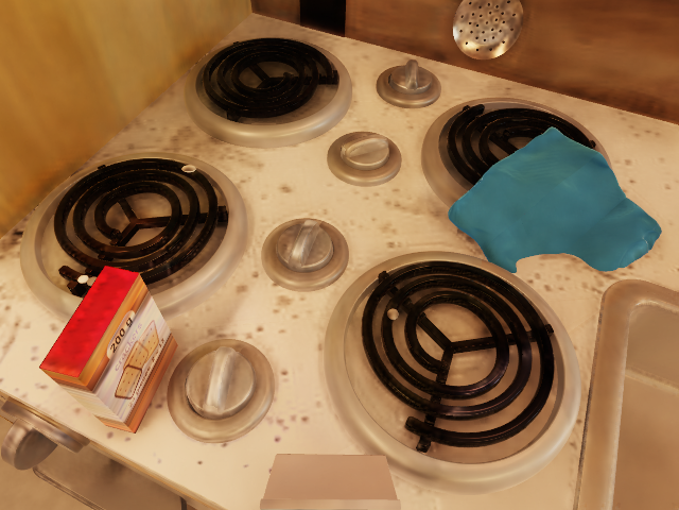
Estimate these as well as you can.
From the camera's viewpoint, is the surface at (239, 50) closer in than the surface at (227, 291)? (yes/no)
no

From the camera's viewpoint, is the blue cloth seen at (511, 202) closer in than the slotted skimmer seen at (482, 51)? (yes/no)
yes

From the camera's viewpoint, is the stove knob seen at (212, 378) closer in than the panel knob seen at (25, 451)? (yes/no)
yes

From the camera's viewpoint, is the surface at (427, 491) closer in than the surface at (512, 190)? (yes/no)
yes

From the camera's viewpoint, is the surface at (319, 311) closer in than the surface at (395, 75)? (yes/no)
yes

How far into the scene is the surface at (155, 468), counting from the camera, in inches?
9.1

What is the true 3D distance from the panel knob seen at (25, 451) to the blue cloth seen at (511, 202), in inches?
12.7

